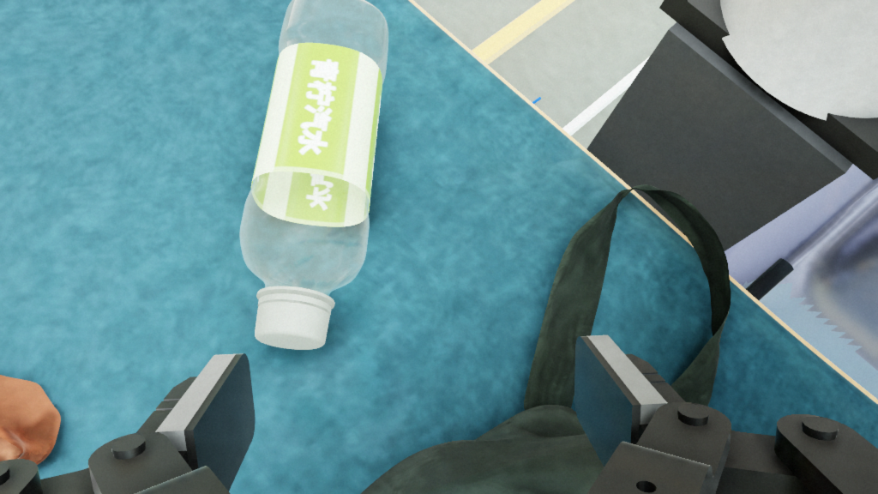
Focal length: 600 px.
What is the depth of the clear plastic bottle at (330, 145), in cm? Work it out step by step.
Real size: about 5.1 cm
Edges: (261, 138), (375, 151)
Apparent size = sqrt((375 - 261)^2 + (151 - 138)^2) = 115 px
Distance from the camera = focal length * real size / apparent size = 600 * 5.1 / 115 = 26.6 cm
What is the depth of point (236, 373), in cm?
13.4
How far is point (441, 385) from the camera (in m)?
0.29
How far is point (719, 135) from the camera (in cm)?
41.8
